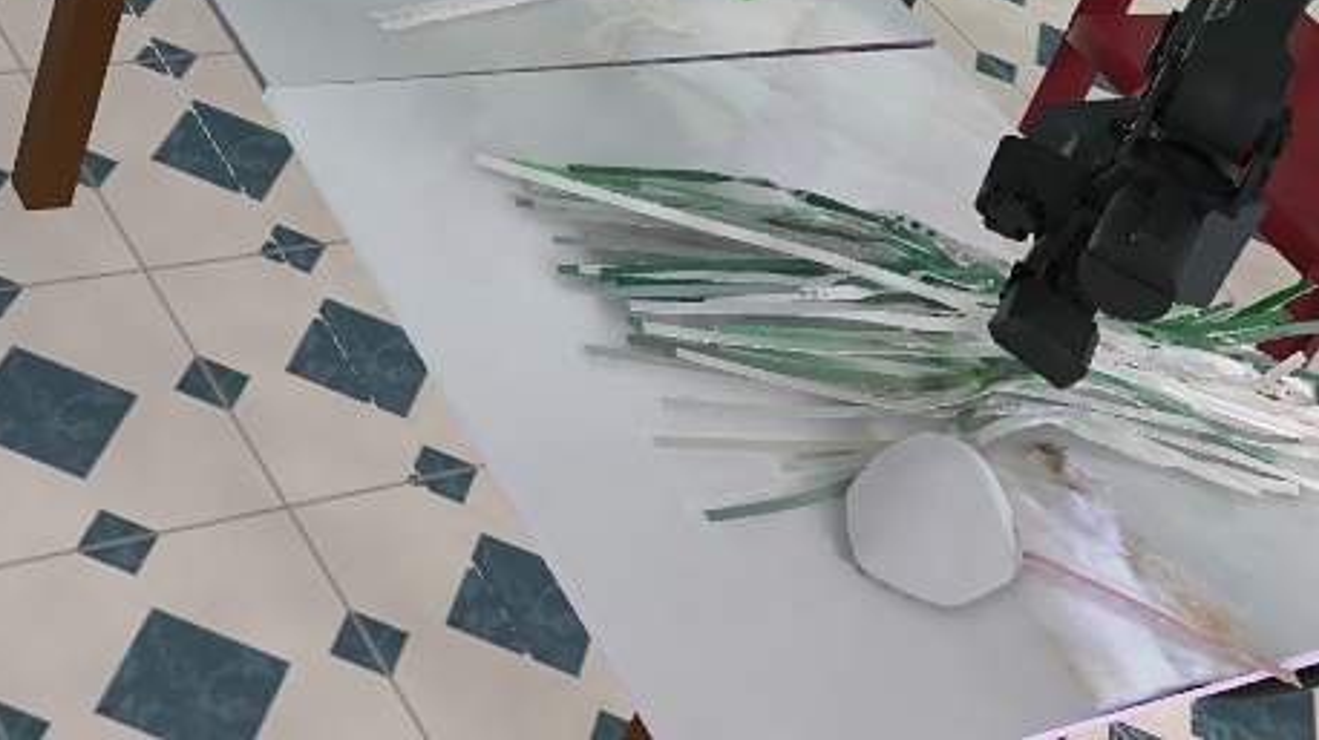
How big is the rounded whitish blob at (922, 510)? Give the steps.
Actual size ~ 10.9 cm
Endpoints: (890, 446), (967, 601)
Size in the image = sqrt((967 - 890)**2 + (601 - 446)**2) = 173 px
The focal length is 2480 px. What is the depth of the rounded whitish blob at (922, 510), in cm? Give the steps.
Distance = focal length * actual size / size in the image = 2480 * 10.9 / 173 = 156.3 cm
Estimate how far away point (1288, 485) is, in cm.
166.1
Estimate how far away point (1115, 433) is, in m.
1.638
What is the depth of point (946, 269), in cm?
170.8
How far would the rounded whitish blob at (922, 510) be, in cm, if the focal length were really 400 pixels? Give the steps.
Distance = focal length * actual size / size in the image = 400 * 10.9 / 173 = 25.2 cm
